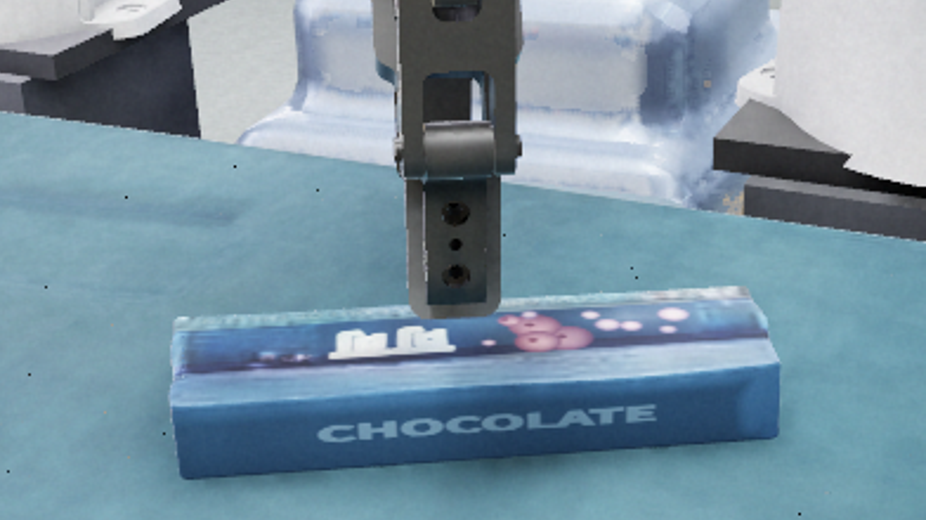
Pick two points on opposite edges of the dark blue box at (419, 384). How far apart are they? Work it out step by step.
Actual size: about 15.9 cm
Edge pixels: (170, 399), (779, 363)
Apparent size = sqrt((779 - 170)^2 + (399 - 363)^2) = 610 px
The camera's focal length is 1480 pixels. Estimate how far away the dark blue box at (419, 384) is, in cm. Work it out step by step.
Distance = focal length * actual size / apparent size = 1480 * 15.9 / 610 = 38.6 cm
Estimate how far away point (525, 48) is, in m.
0.724
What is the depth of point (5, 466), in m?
0.408
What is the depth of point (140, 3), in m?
0.792
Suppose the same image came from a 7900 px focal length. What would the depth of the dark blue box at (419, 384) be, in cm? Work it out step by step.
Distance = focal length * actual size / apparent size = 7900 * 15.9 / 610 = 205.9 cm
